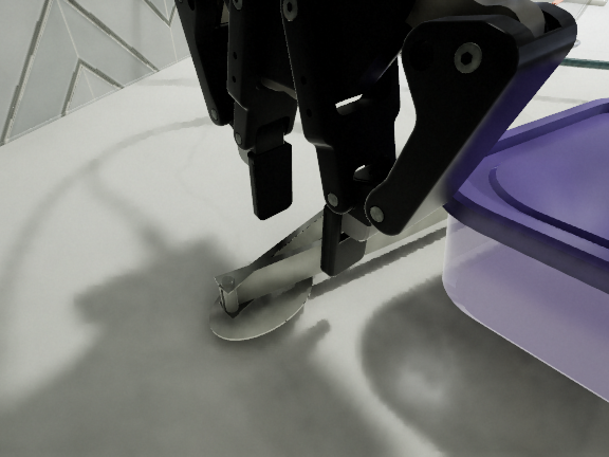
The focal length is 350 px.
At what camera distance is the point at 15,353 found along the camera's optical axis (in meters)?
0.152

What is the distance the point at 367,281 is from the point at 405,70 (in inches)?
5.09

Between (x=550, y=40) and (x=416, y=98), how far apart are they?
2.5 cm

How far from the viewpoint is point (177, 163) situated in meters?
0.279

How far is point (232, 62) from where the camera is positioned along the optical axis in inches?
4.91

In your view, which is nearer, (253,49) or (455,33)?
(455,33)

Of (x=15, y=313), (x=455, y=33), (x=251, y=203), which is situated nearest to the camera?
(x=455, y=33)

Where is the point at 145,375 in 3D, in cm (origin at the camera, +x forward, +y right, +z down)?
(14.8, -6.9, 6.3)

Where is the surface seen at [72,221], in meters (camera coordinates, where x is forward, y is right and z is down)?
(0.222, -0.152, -0.004)

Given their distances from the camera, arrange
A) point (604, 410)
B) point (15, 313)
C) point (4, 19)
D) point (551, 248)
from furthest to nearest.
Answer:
1. point (4, 19)
2. point (15, 313)
3. point (604, 410)
4. point (551, 248)

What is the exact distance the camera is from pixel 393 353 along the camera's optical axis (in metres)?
0.160

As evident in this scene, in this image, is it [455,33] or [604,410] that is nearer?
[455,33]

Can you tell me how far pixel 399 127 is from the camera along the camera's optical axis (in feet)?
1.095

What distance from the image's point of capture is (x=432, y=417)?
141 mm

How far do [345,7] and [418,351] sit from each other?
0.138m

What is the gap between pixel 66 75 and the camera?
0.337 metres

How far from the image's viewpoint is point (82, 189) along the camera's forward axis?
24.9 cm

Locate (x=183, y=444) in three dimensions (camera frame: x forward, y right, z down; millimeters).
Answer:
(129, -45, 80)

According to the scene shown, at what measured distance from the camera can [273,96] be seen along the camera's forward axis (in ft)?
0.460

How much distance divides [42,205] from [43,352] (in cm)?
12.5

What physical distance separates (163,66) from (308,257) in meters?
0.413

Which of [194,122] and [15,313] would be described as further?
[194,122]

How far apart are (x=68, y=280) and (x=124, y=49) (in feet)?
1.061
